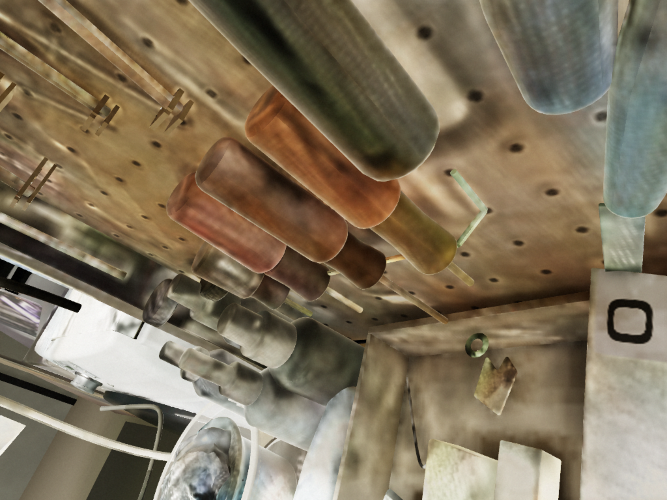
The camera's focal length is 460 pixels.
**Question:** Tell me how far into the scene the beige rectangular block at 458,476 sits, measured from the camera.
[a] 0.07 m
[b] 0.12 m
[c] 0.20 m
[d] 0.04 m
**Answer:** [c]

**Question:** What depth would a depth sensor at the camera report for the long yellowish-brown rod at 81,96?
[a] 0.18 m
[b] 0.12 m
[c] 0.43 m
[d] 0.28 m
**Answer:** [a]

**Question:** Estimate the distance between the camera and the long light brown rod at 100,41.
[a] 0.32 m
[b] 0.15 m
**Answer:** [b]

**Question:** For the dark bottle at 314,347 and pixel 141,135, which is farther from the camera?
[a] pixel 141,135
[b] the dark bottle at 314,347
**Answer:** [b]

**Question:** Looking from the camera, how much further away is the pale grey bottle at 268,414 than pixel 96,88?
[a] 0.10 m
[b] 0.16 m
**Answer:** [a]

**Question:** Estimate the distance between the camera and pixel 51,196.
[a] 0.08 m
[b] 0.55 m
[c] 0.28 m
[d] 0.15 m
**Answer:** [c]

**Question:** If you measured straight from the long light brown rod at 100,41 to the beige rectangular block at 458,476 with a ruler, what would you get?
[a] 0.04 m
[b] 0.22 m
[c] 0.12 m
[d] 0.07 m
**Answer:** [b]

